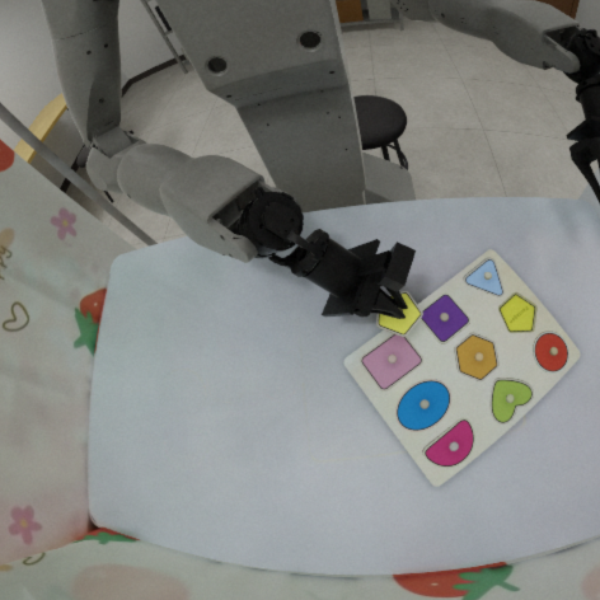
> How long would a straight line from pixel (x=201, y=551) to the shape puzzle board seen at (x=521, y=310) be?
roughly 65.7 centimeters
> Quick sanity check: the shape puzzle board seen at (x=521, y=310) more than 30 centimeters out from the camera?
yes
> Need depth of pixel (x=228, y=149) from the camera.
roughly 189.3 centimeters
